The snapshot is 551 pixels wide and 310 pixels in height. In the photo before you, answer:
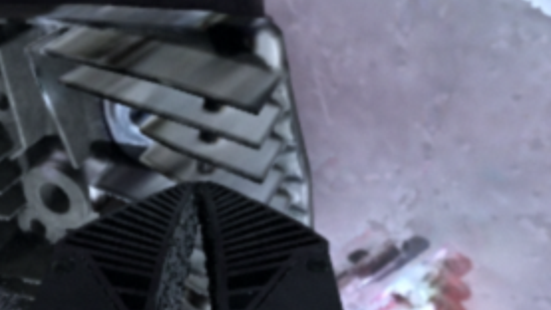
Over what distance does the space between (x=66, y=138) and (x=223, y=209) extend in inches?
2.72

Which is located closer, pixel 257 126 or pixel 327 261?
pixel 327 261

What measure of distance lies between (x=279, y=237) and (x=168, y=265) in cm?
2.6

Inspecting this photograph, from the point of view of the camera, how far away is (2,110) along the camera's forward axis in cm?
21.1

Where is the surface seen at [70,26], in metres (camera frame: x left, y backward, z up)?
(0.069, -0.189, 0.043)

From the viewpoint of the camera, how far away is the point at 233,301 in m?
0.118

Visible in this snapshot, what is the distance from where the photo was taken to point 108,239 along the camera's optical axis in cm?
13.2

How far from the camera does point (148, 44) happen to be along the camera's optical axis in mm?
179

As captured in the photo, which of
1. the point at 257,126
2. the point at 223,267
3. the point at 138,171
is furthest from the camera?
the point at 138,171

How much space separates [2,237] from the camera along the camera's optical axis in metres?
0.238

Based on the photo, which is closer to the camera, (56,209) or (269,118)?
(269,118)

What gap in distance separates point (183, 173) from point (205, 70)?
1.36 inches

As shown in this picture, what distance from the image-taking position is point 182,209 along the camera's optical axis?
148 millimetres

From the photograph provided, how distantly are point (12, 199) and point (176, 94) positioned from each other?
0.091 metres

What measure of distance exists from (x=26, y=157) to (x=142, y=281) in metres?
0.116

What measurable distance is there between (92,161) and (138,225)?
0.238ft

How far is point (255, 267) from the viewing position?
0.125 metres

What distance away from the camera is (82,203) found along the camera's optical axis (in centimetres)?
19.9

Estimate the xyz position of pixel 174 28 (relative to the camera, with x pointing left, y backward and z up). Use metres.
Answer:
(0.032, -0.177, 0.039)

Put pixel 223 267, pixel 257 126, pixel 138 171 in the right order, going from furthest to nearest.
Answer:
pixel 138 171 > pixel 257 126 > pixel 223 267

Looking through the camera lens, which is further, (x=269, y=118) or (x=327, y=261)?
(x=269, y=118)

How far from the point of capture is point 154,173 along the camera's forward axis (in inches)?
7.89

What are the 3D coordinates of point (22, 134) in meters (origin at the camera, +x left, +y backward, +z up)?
(0.086, -0.190, 0.007)
